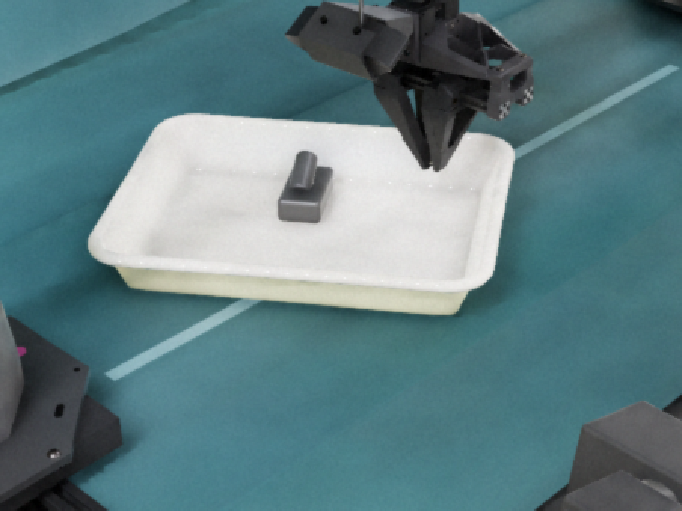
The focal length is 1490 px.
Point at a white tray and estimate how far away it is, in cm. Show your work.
Position in the image: (412, 246)
Opposite edges: (114, 195), (500, 227)
Apparent span = √((500 − 114)² + (227 − 195)²) = 387 px
Actual span ≈ 29.1 cm
Distance from the camera = focal length × actual span ÷ apparent span = 1490 × 29.1 ÷ 387 = 112.0 cm
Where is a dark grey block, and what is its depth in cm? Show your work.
Position in the image: (305, 190)
Opposite edges: (286, 182), (328, 199)
Apparent span = √((328 − 286)² + (199 − 182)²) = 45 px
Actual span ≈ 3.6 cm
Distance from the camera = focal length × actual span ÷ apparent span = 1490 × 3.6 ÷ 45 = 119.2 cm
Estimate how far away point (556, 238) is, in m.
1.145
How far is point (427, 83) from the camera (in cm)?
110.2
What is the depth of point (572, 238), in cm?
114.5
